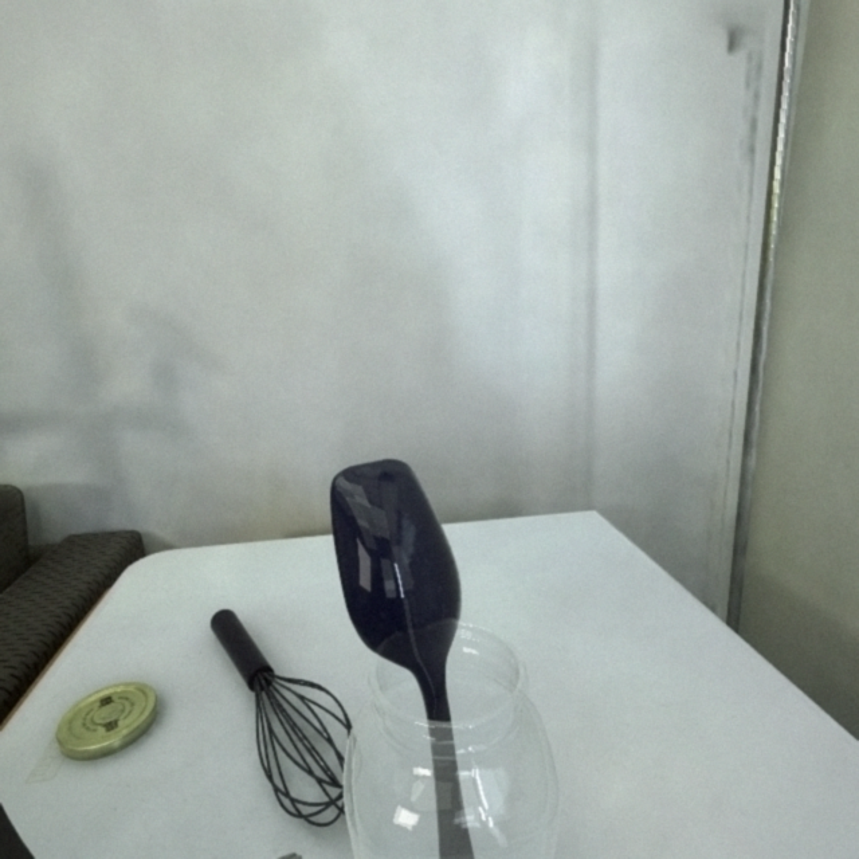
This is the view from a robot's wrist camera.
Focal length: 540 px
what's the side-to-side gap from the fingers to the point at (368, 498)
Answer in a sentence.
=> My estimate is 1.4 inches to the left.
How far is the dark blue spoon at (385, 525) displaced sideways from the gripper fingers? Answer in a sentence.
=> It comes to 1.1 inches to the left.
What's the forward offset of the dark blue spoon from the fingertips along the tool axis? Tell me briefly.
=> Something like 3.8 inches.
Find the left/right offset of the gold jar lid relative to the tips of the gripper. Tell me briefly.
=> Should be 10.2 inches to the left.
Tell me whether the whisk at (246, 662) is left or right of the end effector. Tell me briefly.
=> left
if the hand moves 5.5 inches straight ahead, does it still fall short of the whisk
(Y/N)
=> Y
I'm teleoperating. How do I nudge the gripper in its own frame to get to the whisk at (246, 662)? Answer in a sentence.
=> You'd move 6.4 inches to the left, 5.1 inches down and 10.5 inches forward.
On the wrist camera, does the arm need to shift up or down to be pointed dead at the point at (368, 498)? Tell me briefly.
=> Up in the wrist-cam view.
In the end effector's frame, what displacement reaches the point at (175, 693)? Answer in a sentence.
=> The hand-frame displacement from the fingertips to the point at (175, 693) is 8.8 inches to the left, 6.3 inches down and 10.7 inches forward.
